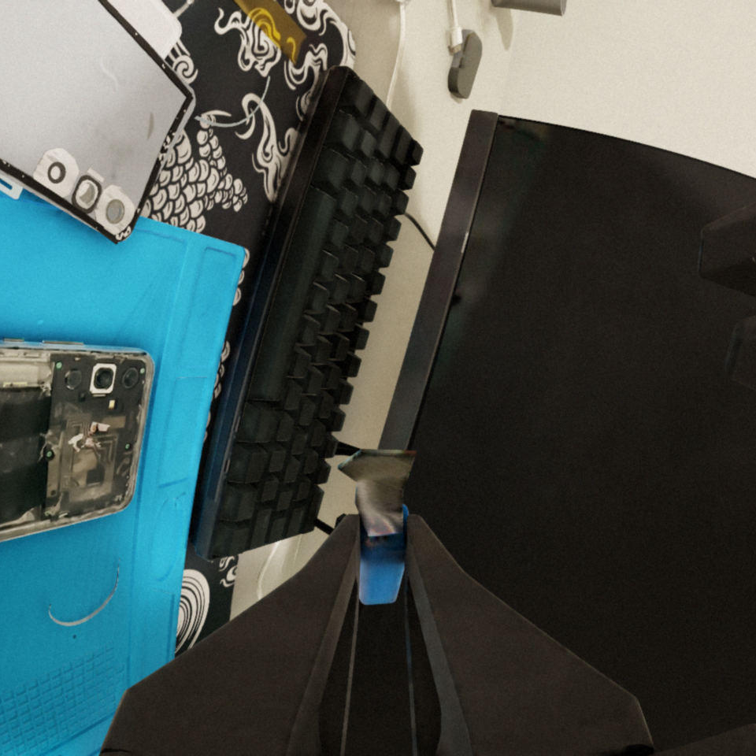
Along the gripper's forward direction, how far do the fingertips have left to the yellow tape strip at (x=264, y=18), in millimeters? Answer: ~162 millimeters.
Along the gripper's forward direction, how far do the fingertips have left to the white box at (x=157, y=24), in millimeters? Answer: ~92 millimeters.
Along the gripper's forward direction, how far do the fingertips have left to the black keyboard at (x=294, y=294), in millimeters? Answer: ~161 millimeters.
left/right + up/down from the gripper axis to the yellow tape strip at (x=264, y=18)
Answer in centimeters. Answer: 6.0 centimeters to the left / 16.5 centimeters up.
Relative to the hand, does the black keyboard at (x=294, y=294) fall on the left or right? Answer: Left.
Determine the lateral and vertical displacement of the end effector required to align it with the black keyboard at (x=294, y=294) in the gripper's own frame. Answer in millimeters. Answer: 47 millimeters to the left / 18 millimeters up.
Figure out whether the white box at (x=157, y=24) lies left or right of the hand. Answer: Left.
